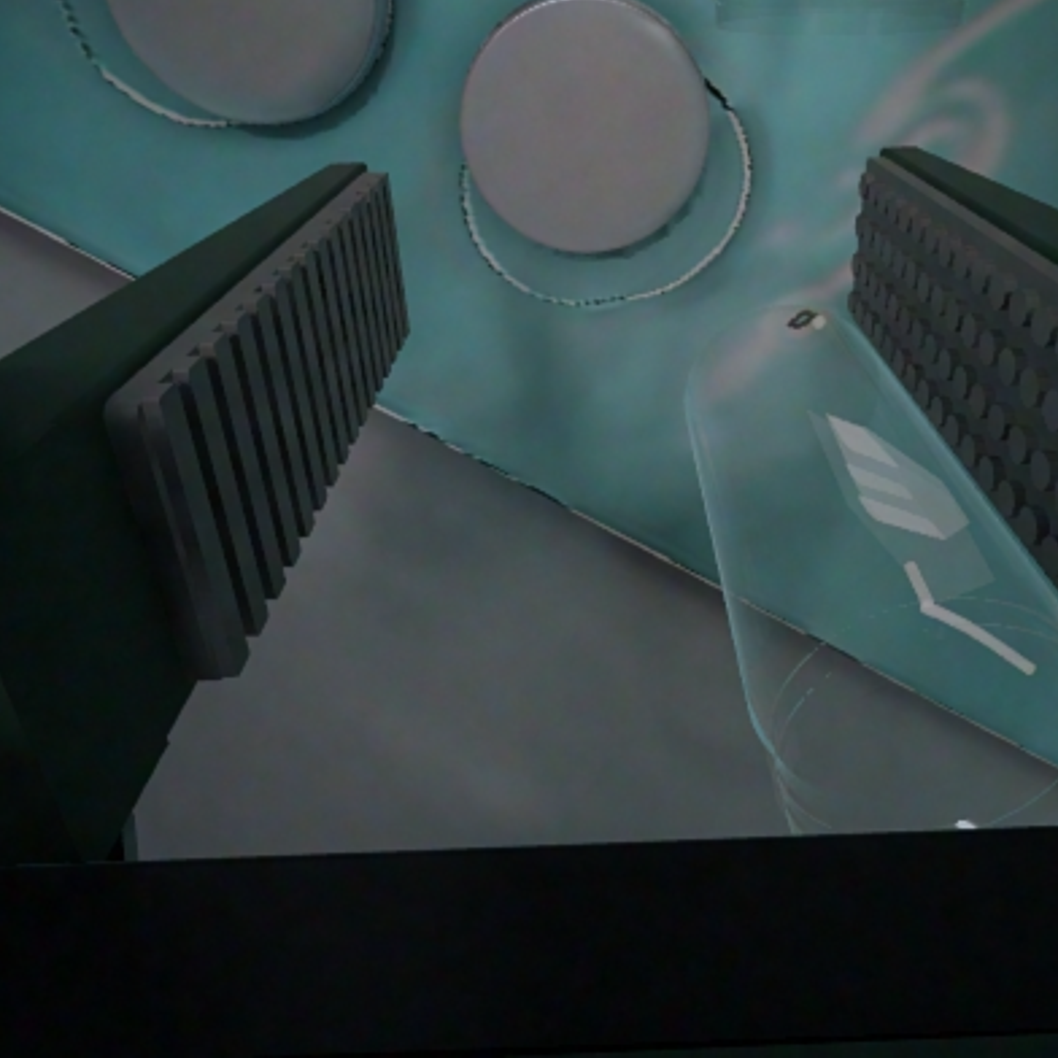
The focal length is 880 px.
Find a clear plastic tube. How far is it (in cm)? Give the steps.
Location: (838, 557)
Edge pixels: (731, 627), (1014, 539)
Apparent size = sqrt((1014 - 731)^2 + (627 - 539)^2) = 296 px
Physical size: about 4.3 cm
Distance = focal length * physical size / apparent size = 880 * 4.3 / 296 = 12.8 cm
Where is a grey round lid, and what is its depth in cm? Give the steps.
Location: (608, 160)
Edge pixels: (458, 120), (709, 120)
Apparent size = 709 - 458 = 251 px
Physical size: about 5.2 cm
Distance = focal length * physical size / apparent size = 880 * 5.2 / 251 = 18.2 cm
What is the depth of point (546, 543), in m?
0.222
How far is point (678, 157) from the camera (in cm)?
18.4
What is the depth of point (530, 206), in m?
0.188
